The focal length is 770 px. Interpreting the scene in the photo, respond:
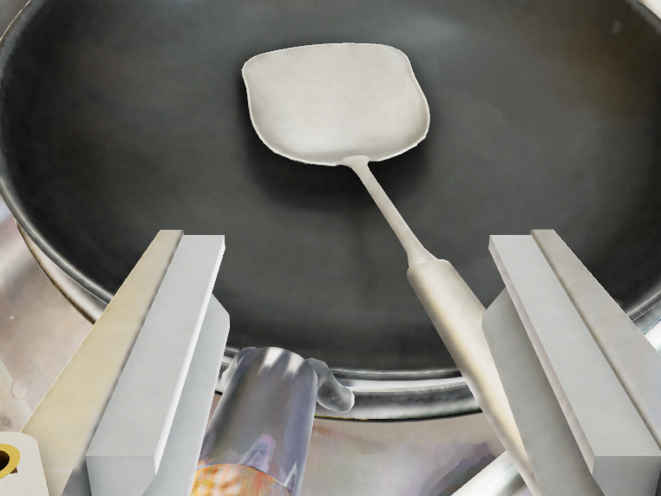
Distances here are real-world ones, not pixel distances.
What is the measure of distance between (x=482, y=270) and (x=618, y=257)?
2.44 inches

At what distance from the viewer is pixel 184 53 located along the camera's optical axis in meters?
0.436

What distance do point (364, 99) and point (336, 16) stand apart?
0.068m

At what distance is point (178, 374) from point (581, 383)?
0.168 ft

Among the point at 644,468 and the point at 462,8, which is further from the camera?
the point at 462,8

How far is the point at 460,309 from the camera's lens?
25.6cm

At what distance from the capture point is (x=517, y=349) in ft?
0.420

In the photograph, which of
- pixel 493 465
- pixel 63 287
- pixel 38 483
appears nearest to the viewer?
pixel 38 483

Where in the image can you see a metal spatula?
[293,119]

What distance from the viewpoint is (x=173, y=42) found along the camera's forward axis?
43.4cm

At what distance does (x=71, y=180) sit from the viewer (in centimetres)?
35.0

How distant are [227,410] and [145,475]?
0.380 ft

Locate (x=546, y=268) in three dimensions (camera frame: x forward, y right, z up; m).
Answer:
(0.127, 0.036, -0.003)

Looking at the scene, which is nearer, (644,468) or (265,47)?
(644,468)

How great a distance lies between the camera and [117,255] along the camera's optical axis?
33.1cm

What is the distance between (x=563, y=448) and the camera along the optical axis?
104 millimetres

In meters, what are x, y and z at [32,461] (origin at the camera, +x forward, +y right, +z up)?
(0.074, -0.029, -0.021)

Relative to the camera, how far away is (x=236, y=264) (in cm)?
36.2
